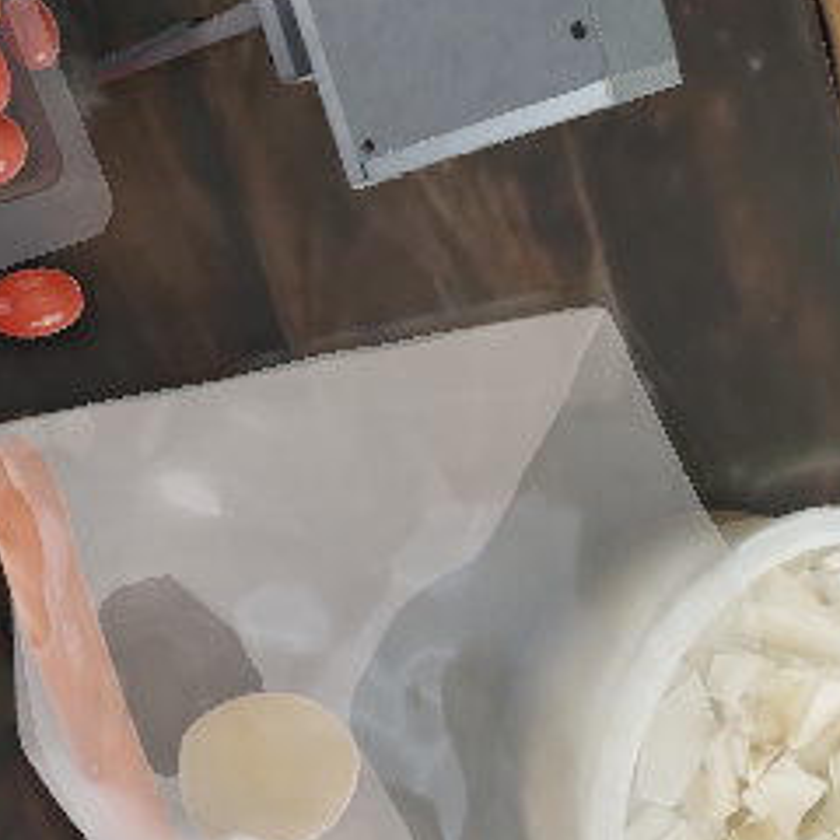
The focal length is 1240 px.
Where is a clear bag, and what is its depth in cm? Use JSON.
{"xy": [411, 691], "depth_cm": 45.8}
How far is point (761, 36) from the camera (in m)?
0.552
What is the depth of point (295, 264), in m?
0.470
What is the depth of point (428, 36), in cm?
31.4
